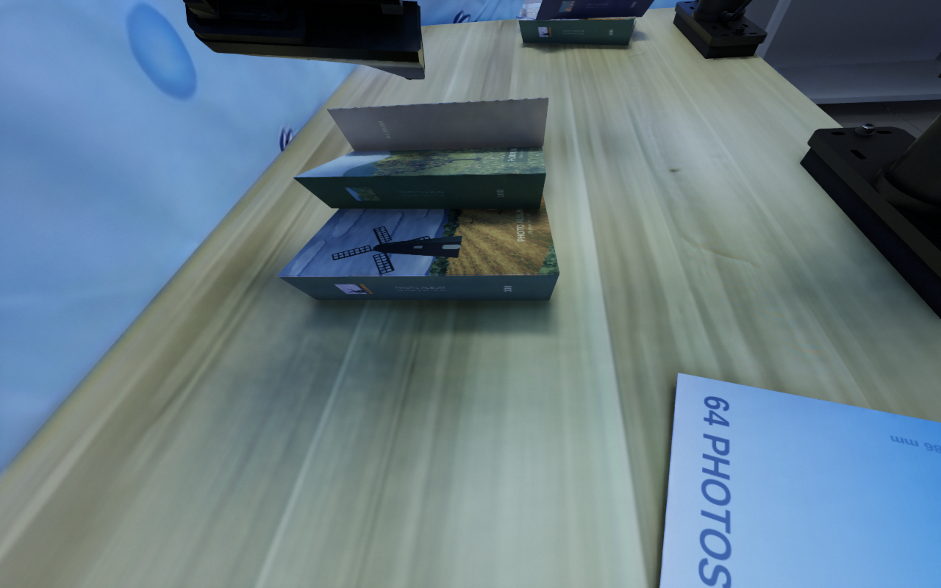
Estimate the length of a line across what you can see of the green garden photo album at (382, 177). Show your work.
True span ≈ 17.7 cm
Endpoints: (294, 177), (545, 177)
Span in pixels = 545 - 294 = 251 px
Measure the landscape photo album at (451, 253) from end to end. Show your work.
True span ≈ 17.6 cm
Endpoints: (285, 266), (554, 246)
Span in pixels = sqrt((554 - 285)^2 + (266 - 246)^2) = 270 px
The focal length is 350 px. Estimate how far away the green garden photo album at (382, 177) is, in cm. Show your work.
Distance from the camera = focal length * true span / span in pixels = 350 * 17.7 / 251 = 24.7 cm
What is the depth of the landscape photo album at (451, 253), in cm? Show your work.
Distance from the camera = focal length * true span / span in pixels = 350 * 17.6 / 270 = 22.8 cm
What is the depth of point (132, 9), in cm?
25.3
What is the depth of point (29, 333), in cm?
21.2
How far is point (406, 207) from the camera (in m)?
0.286
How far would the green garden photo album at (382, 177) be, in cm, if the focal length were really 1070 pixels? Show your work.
Distance from the camera = focal length * true span / span in pixels = 1070 * 17.7 / 251 = 75.5 cm
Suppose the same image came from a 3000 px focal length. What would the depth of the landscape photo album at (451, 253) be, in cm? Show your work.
Distance from the camera = focal length * true span / span in pixels = 3000 * 17.6 / 270 = 195.6 cm
